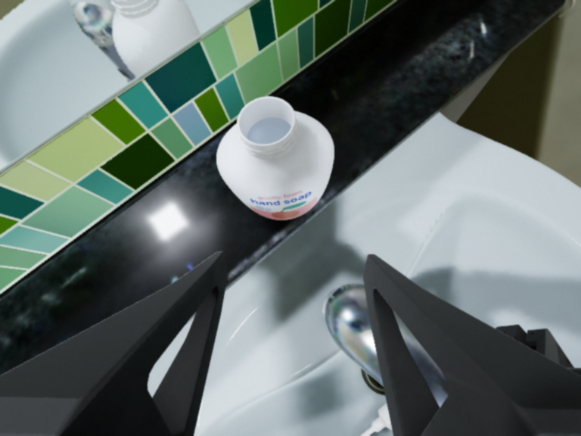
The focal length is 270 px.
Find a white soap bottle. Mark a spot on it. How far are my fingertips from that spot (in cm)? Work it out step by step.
Where the fingertips would meet: at (295, 263), depth: about 11.9 cm
White soap bottle: at (300, 157), depth: about 16.6 cm
Forward = object depth - fingertip depth = 16.6 - 11.9 = 4.7 cm
Right of the fingertips: about 0.4 cm
Down from the fingertips: about -5.8 cm
Distance = sqrt(forward^2 + right^2 + down^2) = sqrt(4.7^2 + 0.4^2 + (-5.8)^2) = 7.5 cm
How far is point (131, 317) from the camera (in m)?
0.064
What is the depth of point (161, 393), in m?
0.087
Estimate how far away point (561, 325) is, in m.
0.319
